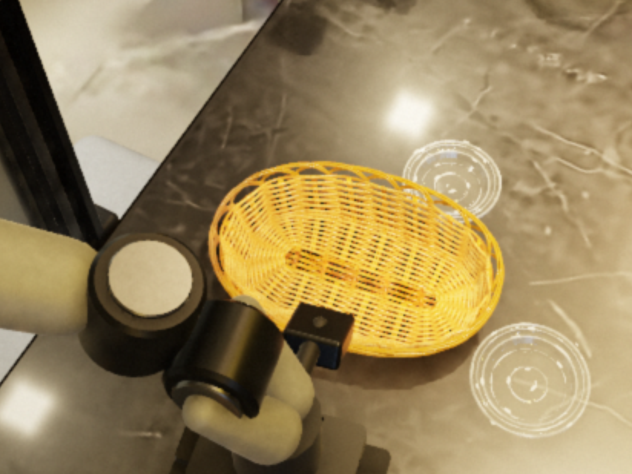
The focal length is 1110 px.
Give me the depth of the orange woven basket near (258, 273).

0.926 m

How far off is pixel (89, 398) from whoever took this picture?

0.885 m

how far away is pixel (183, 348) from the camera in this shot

0.636 m

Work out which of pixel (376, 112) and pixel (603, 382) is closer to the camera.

Pixel (603, 382)

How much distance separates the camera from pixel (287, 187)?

0.934 m

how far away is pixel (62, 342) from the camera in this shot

0.909 m

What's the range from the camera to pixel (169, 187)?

0.978 m

